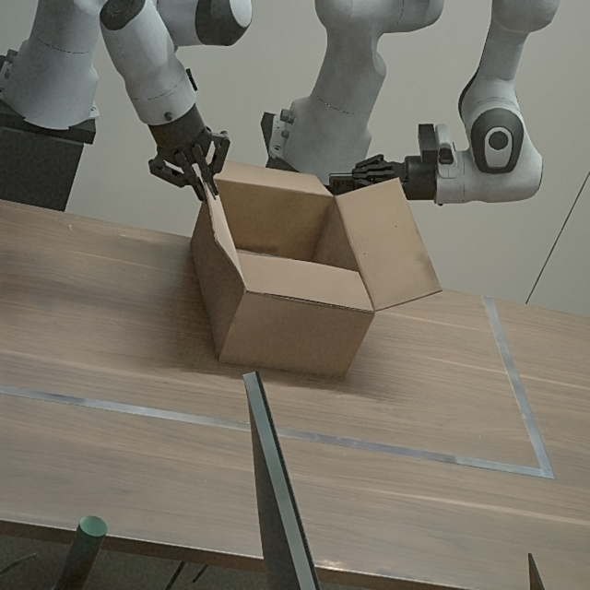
distance camera the brown cardboard box at (372,266)
[feet] Tell me briefly.

About 8.8 feet.

Given 4.7 feet, is the surface at (223,258) nearer the camera than that? True or false?

False.

How far into the scene is the surface at (131,446), counting from the camera in feet? Tell me briefly.

I'd say 7.8 feet.

What is the depth value of the surface at (51,262) in feet? Tell me briefly.

The camera is 8.8 feet from the surface at (51,262).

Is it the case that the surface at (27,137) is closer to the camera than the surface at (545,507)? True or false?

False.

Let me know the depth of the surface at (331,377). [feet] Tell me briefly.

8.8 feet or so.

How far is the surface at (487,137) from me, looking through this camera in feet? Tell me briefly.

The surface at (487,137) sits about 9.4 feet away.

